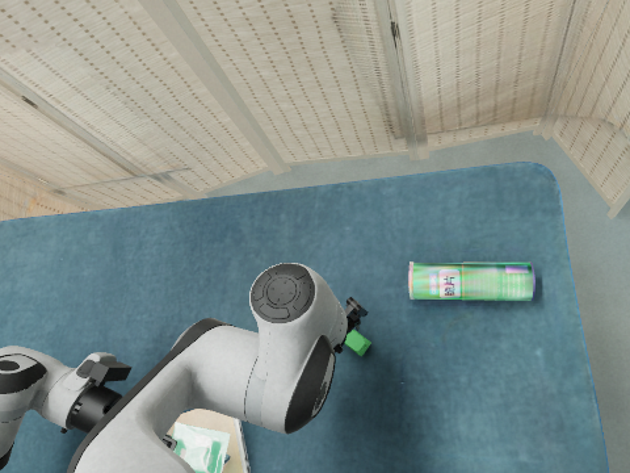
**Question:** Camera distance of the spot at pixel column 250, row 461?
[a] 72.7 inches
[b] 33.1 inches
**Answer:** b

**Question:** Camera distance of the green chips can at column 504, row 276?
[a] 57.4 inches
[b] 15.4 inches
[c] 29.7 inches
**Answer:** c

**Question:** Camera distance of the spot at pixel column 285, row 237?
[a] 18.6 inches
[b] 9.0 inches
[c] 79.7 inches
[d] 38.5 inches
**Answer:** d

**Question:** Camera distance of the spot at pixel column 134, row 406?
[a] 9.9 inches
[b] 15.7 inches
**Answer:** b

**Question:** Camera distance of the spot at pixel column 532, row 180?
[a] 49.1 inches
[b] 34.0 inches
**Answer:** b

